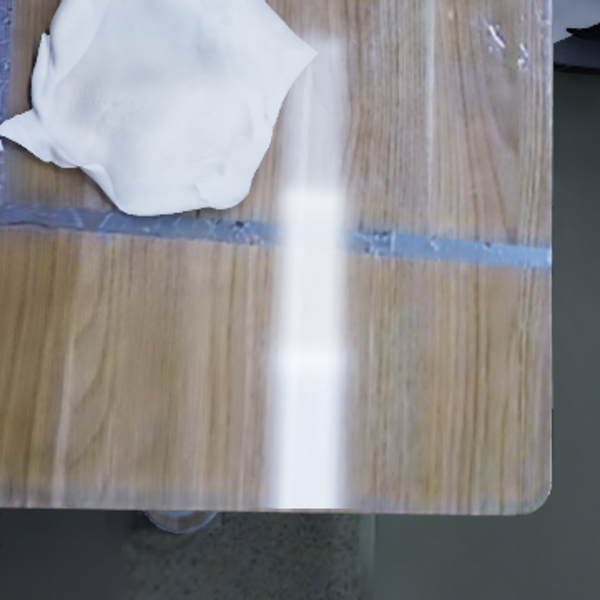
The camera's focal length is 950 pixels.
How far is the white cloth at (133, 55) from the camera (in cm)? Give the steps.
Real span: about 18.8 cm
Edge pixels: (53, 16), (274, 125)
Span in the image = sqrt((274 - 53)^2 + (125 - 16)^2) = 246 px
Distance = focal length * real span / span in the image = 950 * 18.8 / 246 = 72.6 cm
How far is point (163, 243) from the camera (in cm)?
74.7
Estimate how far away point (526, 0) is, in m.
0.838
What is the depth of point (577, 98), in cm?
179.9
